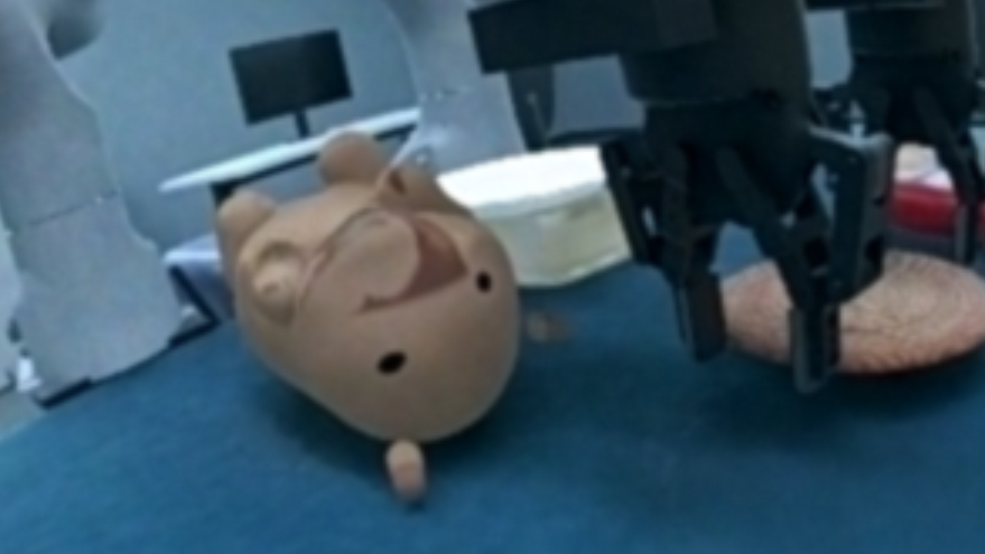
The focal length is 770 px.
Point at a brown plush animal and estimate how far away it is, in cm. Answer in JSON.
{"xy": [361, 330], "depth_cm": 31.5}
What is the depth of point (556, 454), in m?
0.34
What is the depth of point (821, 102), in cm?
40.7
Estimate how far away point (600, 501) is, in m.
0.30
